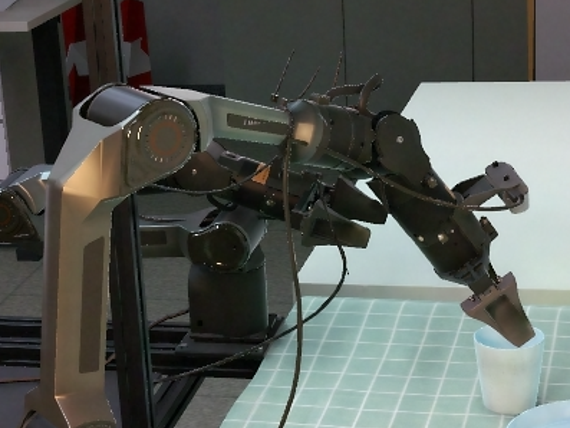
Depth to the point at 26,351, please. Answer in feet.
Maybe 6.2 ft.
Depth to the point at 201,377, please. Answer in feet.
Maybe 6.1 ft.
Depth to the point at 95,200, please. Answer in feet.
Maybe 4.0 ft.
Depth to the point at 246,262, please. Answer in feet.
Maybe 5.9 ft.
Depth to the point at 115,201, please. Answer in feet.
Maybe 4.0 ft.
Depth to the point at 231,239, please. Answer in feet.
Maybe 5.9 ft.
